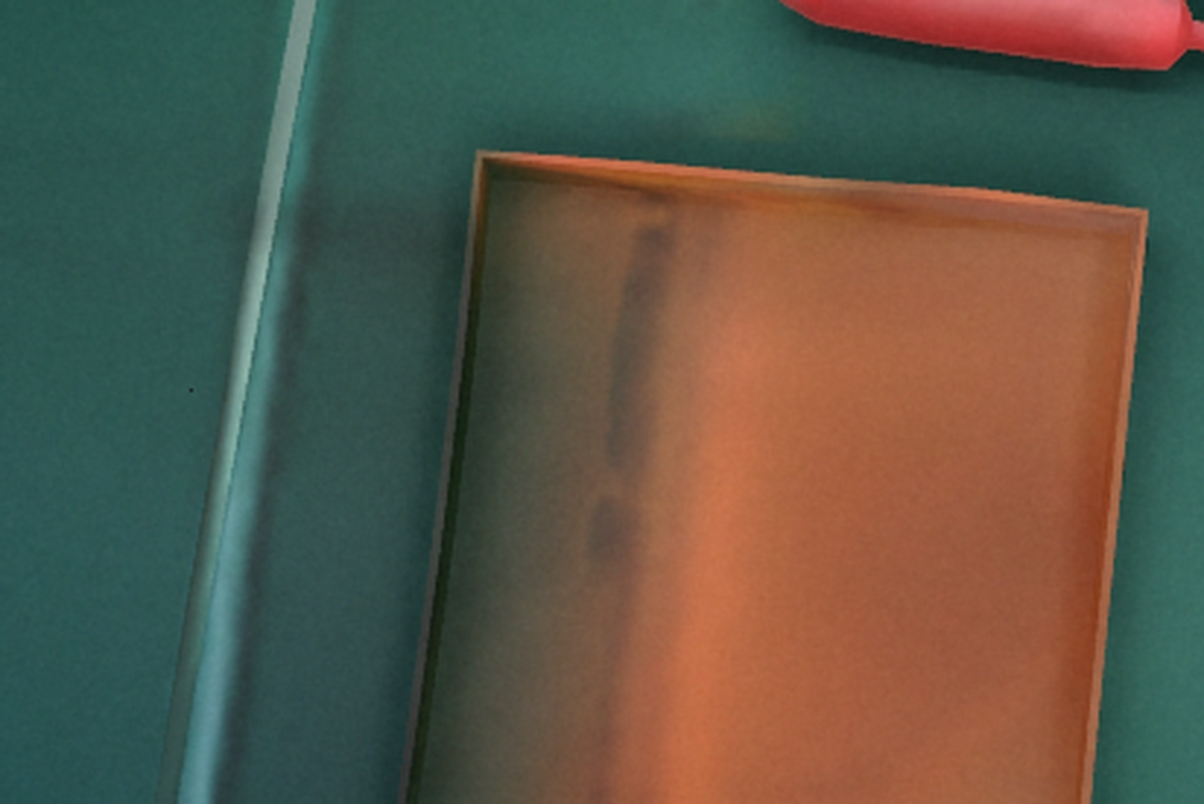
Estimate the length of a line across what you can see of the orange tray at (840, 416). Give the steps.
Physical span ≈ 15.2 cm
Edge pixels: (433, 537), (1110, 600)
Span in the image = √((1110 - 433)² + (600 - 537)²) = 680 px
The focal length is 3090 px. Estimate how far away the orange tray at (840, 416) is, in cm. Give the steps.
Distance = focal length · physical span / span in the image = 3090 · 15.2 / 680 = 69.1 cm
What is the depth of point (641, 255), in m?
0.700
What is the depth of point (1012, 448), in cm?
69.7
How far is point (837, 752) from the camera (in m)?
0.689
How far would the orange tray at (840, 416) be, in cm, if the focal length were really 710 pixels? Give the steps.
Distance = focal length · physical span / span in the image = 710 · 15.2 / 680 = 15.9 cm
